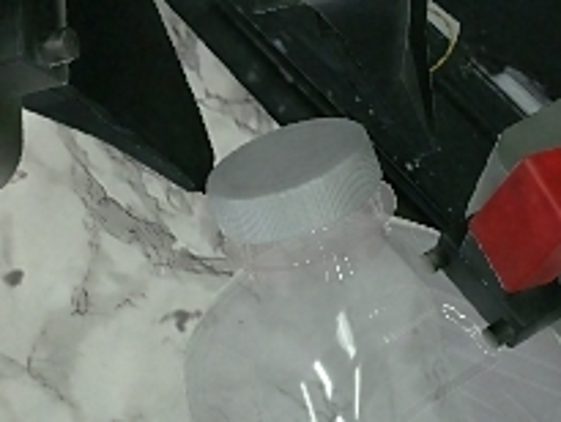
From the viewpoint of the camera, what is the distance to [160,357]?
578mm

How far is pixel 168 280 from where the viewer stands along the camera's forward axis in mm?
590

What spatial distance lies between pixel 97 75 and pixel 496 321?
0.343 ft

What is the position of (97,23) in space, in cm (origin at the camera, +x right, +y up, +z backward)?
(-4.0, 4.1, -28.4)

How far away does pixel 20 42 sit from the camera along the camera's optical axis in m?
0.154

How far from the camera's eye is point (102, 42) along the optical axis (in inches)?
11.21

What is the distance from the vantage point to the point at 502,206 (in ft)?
0.689

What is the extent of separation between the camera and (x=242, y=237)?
0.303 meters

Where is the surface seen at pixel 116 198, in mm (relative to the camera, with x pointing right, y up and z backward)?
(-76, 6, -603)

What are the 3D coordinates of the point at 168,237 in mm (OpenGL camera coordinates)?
(-51, -12, -597)

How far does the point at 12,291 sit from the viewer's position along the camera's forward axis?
58.7 centimetres

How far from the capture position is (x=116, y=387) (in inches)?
22.57

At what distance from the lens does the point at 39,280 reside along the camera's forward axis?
1.931 feet
